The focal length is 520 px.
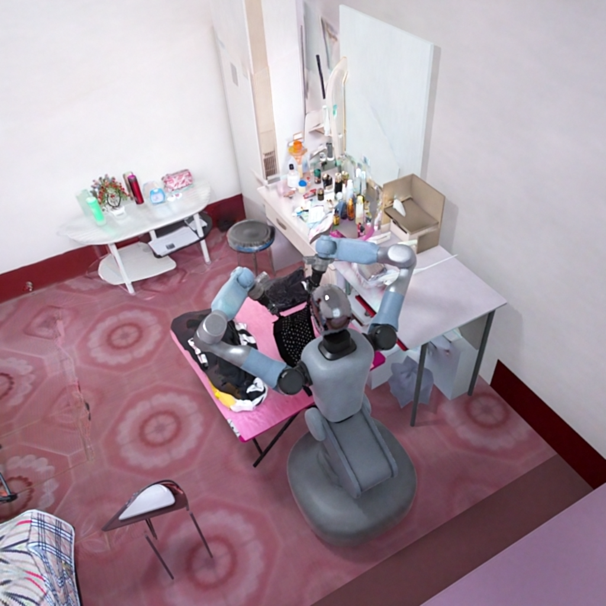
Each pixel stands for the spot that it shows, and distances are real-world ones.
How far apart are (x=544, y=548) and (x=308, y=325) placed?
134.3 cm

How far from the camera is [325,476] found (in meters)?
2.38

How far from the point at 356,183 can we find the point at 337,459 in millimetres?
1657

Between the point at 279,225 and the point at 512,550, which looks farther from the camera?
the point at 279,225

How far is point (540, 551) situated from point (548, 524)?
11.8 cm

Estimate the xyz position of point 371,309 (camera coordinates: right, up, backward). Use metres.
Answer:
(0.338, -0.034, -2.577)

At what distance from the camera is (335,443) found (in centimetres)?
217.2

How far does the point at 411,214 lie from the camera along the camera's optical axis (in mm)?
2730

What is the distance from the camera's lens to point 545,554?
71.83 inches

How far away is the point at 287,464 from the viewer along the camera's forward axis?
2.49 metres

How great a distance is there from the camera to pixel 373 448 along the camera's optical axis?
2196mm

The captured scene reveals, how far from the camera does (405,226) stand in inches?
104.58

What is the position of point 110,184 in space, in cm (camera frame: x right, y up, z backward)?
(-130.6, 80.3, -353.9)

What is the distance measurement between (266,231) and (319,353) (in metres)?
1.74

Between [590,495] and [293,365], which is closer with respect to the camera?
[590,495]

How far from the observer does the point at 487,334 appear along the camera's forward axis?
8.523 ft
